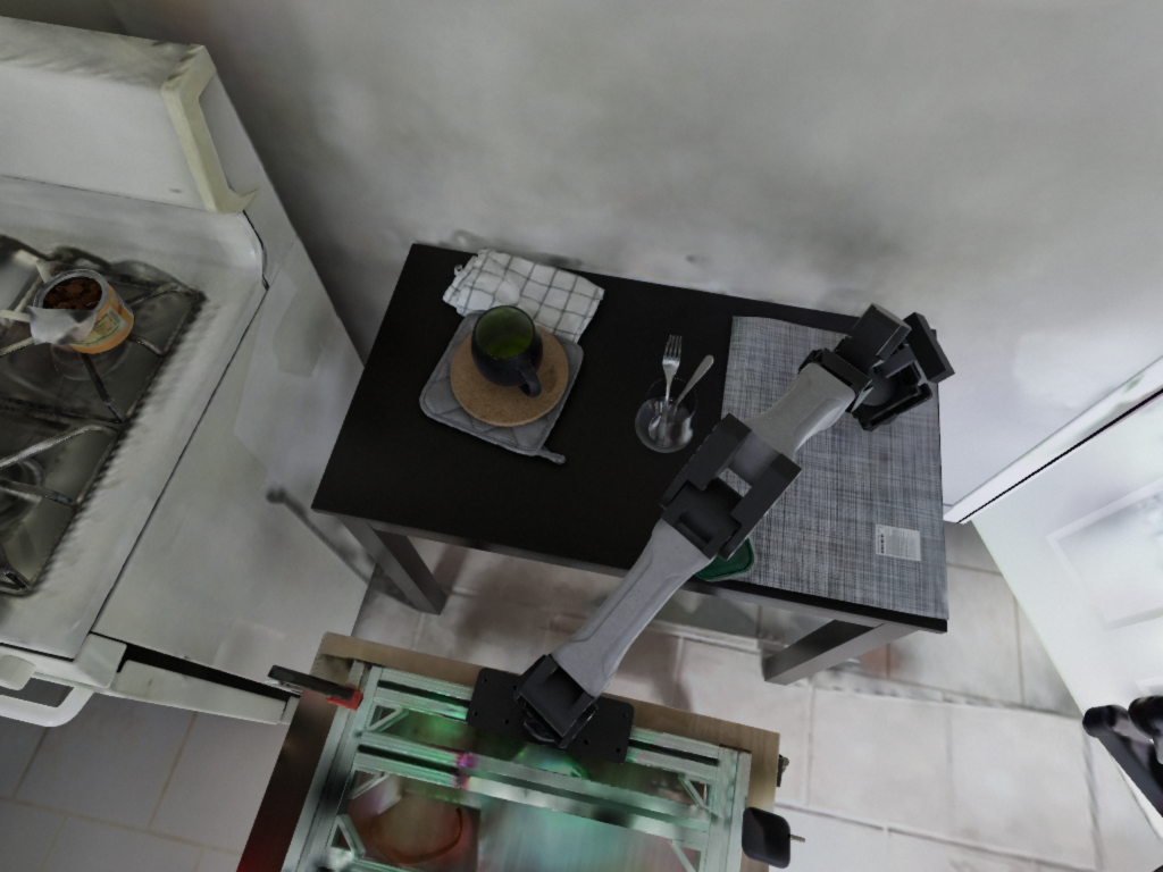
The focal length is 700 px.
* **width (the black mug at [517, 362]):** 10.2 centimetres
* **the gray pot holder vs the orange can nearer:** The orange can
* **the white checked towel depth value:** 113.3 centimetres
